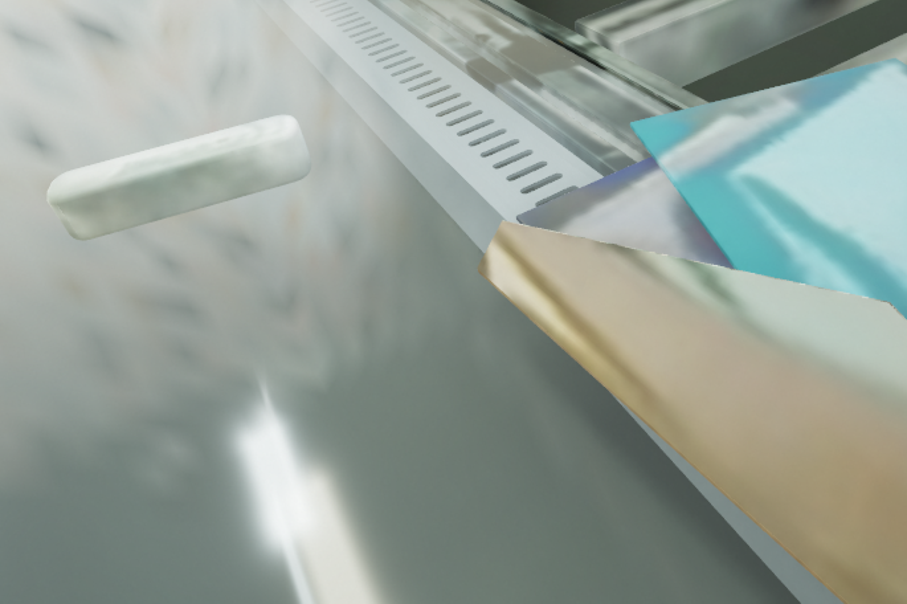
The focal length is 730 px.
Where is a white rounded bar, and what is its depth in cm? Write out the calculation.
Location: (245, 167)
Edge pixels: (54, 212), (305, 141)
Size in pixels = √((305 - 54)² + (212 - 141)²) = 261 px
Actual size ≈ 9.4 cm
Depth = focal length · actual size / size in pixels = 730 · 9.4 / 261 = 26.3 cm
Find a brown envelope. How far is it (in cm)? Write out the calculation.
Location: (825, 400)
Edge pixels: (702, 475), (864, 296)
Size in pixels = √((864 - 702)² + (475 - 296)²) = 241 px
Actual size ≈ 5.3 cm
Depth = focal length · actual size / size in pixels = 730 · 5.3 / 241 = 16.1 cm
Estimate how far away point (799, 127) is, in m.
0.257
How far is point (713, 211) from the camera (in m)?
0.228
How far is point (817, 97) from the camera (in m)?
0.271
